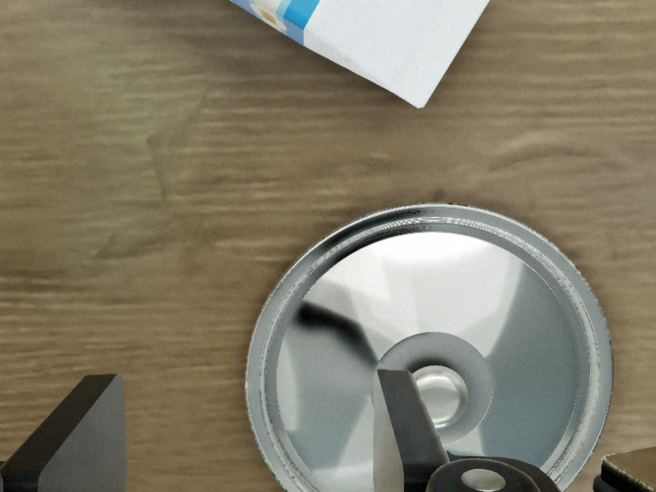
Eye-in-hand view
distance camera the point at (518, 26)
Measure in inches. Leave out the unit.
6.8

What distance is the point at (41, 20) from the camera at in inches? Leave out the unit.
6.7

Give me the range from the camera to the point at (43, 220). Measure in inches. Leave out the unit.
7.0

what's the real distance the point at (70, 120) to the point at (95, 8)
Measure in inches. Leave out the unit.
1.1

How far back from the lens is the point at (323, 136) in inches? Leave out the unit.
7.0

What distance is the point at (70, 120) from the camera at in inches? Leave out the unit.
6.9

